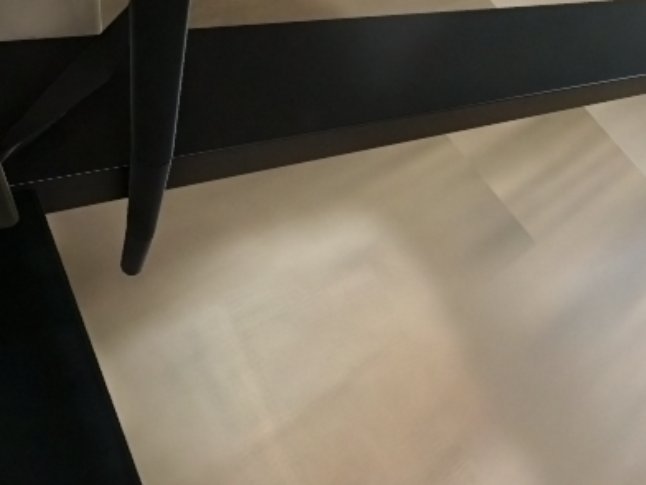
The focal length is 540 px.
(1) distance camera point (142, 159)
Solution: I'd say 15.6 cm.
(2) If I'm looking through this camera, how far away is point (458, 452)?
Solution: 31.5 cm.
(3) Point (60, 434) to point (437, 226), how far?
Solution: They're about 30.2 cm apart.
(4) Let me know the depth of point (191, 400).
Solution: About 28.8 cm.
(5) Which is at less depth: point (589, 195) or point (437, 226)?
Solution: point (437, 226)
